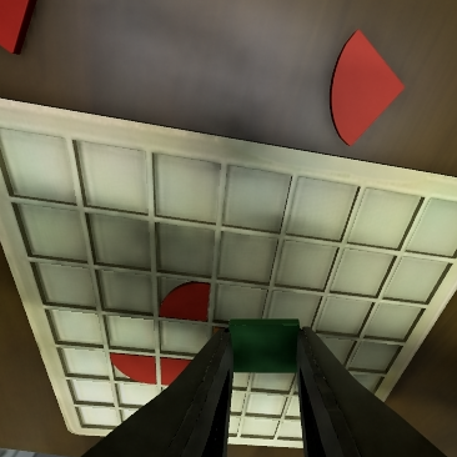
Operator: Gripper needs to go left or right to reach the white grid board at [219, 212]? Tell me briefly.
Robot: Hmm, left.
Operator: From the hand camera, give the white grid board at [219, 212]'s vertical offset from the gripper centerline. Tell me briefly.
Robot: Around 3.7 centimetres up, I think.
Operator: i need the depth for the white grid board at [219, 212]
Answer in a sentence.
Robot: I'd estimate 11.2 centimetres.
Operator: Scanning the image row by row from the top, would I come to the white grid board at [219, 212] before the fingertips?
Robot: Yes.
